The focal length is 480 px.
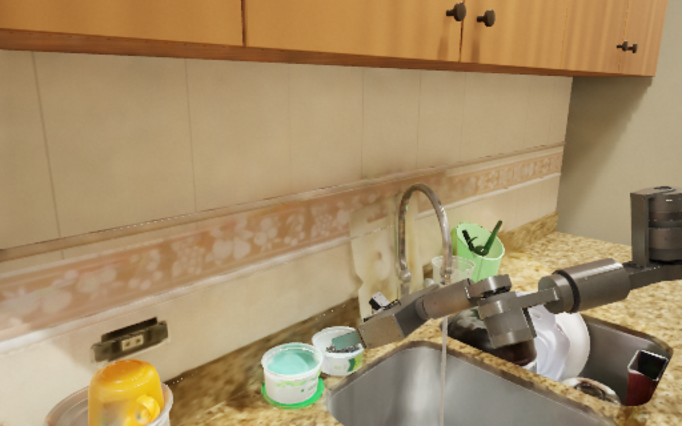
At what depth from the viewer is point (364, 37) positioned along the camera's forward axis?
613mm

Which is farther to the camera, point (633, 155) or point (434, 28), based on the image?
point (633, 155)

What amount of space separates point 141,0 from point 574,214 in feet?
6.02

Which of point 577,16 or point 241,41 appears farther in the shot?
point 577,16

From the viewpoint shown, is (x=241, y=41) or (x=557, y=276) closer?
(x=241, y=41)

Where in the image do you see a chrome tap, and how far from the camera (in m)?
(445,268), 0.923 m

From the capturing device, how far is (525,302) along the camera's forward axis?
72.4cm

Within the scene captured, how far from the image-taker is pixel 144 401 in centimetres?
57.5

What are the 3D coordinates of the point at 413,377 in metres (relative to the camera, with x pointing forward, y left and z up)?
(1.124, -0.169, -0.384)

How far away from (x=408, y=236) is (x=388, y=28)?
2.161ft

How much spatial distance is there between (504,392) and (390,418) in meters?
0.27

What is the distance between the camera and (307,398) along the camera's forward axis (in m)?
0.89

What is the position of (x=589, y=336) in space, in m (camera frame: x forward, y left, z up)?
(1.236, -0.637, -0.316)

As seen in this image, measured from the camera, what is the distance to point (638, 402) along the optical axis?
104.6 centimetres

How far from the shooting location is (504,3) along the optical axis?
84.0cm

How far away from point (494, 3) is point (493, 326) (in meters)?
0.54

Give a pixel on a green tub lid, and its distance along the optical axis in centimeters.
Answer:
[321, 385], 92.9 centimeters

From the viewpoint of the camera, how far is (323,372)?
97.5cm

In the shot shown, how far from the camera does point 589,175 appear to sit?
1.82m
